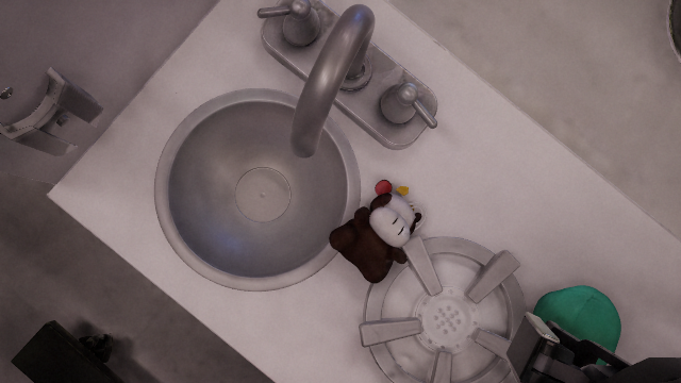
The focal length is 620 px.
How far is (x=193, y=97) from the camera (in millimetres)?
507

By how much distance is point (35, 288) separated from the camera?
90.1cm

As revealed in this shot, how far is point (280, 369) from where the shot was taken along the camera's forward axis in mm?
493

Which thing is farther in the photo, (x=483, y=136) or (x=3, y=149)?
(x=483, y=136)

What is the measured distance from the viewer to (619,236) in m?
0.520

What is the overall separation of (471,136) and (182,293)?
0.267 metres

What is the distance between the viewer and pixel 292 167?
565 millimetres

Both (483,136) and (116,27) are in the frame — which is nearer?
(116,27)

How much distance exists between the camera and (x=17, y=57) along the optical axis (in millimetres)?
333

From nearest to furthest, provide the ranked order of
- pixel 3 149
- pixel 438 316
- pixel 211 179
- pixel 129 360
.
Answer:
pixel 3 149 → pixel 438 316 → pixel 211 179 → pixel 129 360

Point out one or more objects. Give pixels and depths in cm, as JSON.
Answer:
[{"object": "toy tap knob", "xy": [401, 99], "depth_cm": 45.2}, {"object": "plush toy", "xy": [366, 251], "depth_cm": 47.7}, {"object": "toy tap spout", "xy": [329, 77], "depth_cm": 35.1}]

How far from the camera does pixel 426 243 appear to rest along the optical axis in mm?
498

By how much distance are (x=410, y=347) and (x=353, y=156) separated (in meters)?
0.159

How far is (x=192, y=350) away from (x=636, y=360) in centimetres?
61.5

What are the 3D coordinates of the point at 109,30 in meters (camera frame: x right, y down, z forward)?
(-0.147, -0.102, 0.396)

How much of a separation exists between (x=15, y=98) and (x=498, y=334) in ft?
1.261

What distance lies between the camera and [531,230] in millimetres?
516

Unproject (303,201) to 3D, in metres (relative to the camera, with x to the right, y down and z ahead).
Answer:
(-0.033, 0.009, 0.562)
